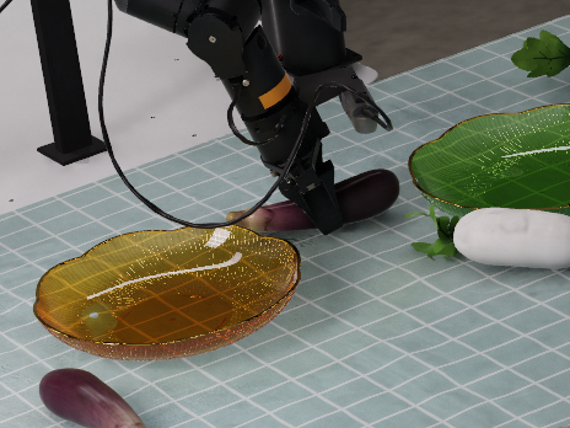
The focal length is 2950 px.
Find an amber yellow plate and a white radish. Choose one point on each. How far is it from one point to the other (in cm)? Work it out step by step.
Amber yellow plate: at (170, 292), depth ≈ 275.0 cm
White radish: at (515, 246), depth ≈ 266.4 cm
Offset in the image plane ≈ 31.2 cm
Depth offset = 275.0 - 266.4 = 8.6 cm
Distance = √(offset in the image plane² + depth offset²) = √(31.2² + 8.6²) = 32.4 cm
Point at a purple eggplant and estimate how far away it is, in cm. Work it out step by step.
Position in the image: (356, 207)
Opposite edges: (361, 173), (376, 216)
Span in pixels = √((376 - 361)² + (216 - 173)²) = 46 px
Physical span ≈ 4.3 cm
Depth = focal length · physical span / span in pixels = 2950 · 4.3 / 46 = 275.8 cm
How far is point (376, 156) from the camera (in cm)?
297.2
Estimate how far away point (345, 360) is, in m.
2.576
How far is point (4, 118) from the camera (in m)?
3.233
